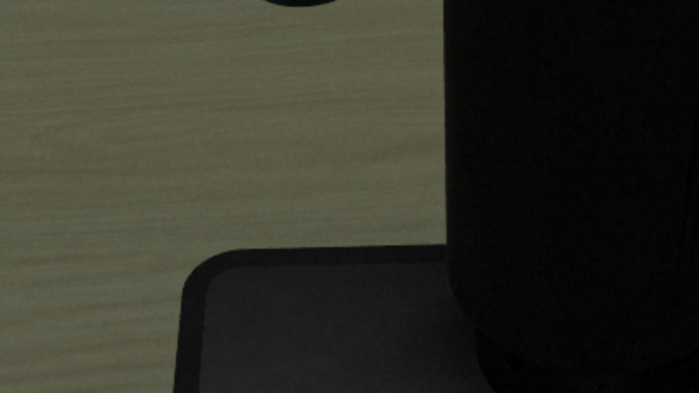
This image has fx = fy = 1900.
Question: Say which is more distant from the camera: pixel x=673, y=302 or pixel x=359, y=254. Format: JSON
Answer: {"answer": "pixel x=359, y=254"}

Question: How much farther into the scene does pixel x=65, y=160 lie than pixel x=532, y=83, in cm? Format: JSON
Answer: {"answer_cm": 39.5}

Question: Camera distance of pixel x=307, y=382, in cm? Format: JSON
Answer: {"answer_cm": 31.3}

